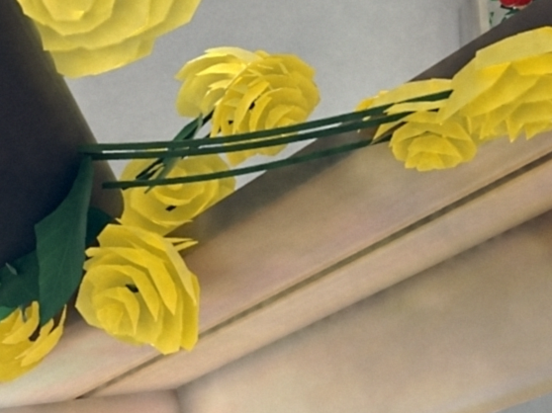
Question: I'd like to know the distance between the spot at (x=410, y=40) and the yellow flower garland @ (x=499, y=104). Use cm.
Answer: 92.0

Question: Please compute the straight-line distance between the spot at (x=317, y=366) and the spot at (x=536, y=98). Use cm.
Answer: 17.9

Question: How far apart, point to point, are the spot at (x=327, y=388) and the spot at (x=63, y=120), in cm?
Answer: 18.6

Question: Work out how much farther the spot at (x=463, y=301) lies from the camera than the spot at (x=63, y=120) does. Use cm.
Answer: 12.7

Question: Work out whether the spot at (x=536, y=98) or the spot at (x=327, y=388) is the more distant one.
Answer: spot at (x=327, y=388)

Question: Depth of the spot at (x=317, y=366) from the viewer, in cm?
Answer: 22.8

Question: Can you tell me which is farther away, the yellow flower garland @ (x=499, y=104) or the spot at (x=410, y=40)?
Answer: spot at (x=410, y=40)

